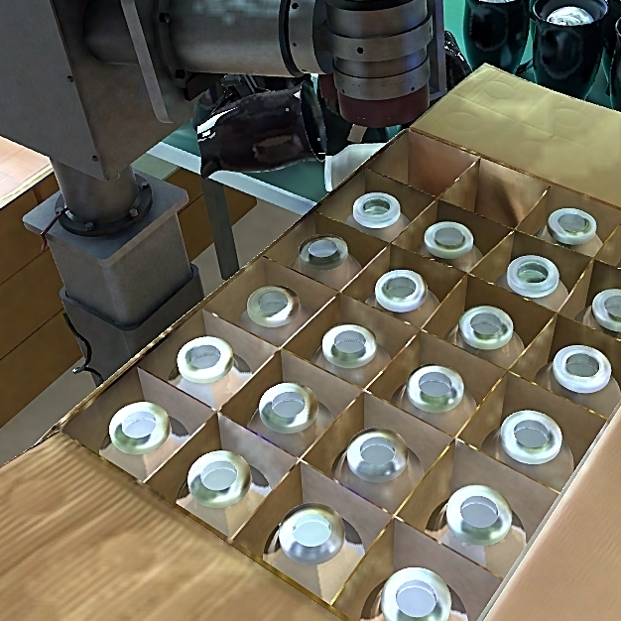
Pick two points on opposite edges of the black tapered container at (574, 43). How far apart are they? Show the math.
Actual size ≈ 12.3 cm
Opposite edges: (533, 38), (603, 48)
Size in the image = √((603 - 533)² + (48 - 38)²) = 71 px
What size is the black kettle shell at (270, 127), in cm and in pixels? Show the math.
Actual size ≈ 21.2 cm
Opposite edges: (197, 137), (324, 121)
Size in the image = √((324 - 197)² + (137 - 121)²) = 128 px
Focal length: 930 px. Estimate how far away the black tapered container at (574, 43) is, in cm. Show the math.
Depth = focal length × actual size / size in the image = 930 × 12.3 / 71 = 161.1 cm
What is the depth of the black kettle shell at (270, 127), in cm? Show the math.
Depth = focal length × actual size / size in the image = 930 × 21.2 / 128 = 154.0 cm
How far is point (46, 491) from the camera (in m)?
0.83
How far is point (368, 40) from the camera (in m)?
0.86
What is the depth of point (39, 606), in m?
0.73
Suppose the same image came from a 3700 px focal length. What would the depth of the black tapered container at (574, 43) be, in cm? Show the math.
Depth = focal length × actual size / size in the image = 3700 × 12.3 / 71 = 641.0 cm
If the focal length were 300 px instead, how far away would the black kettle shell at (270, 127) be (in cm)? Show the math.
Depth = focal length × actual size / size in the image = 300 × 21.2 / 128 = 49.7 cm
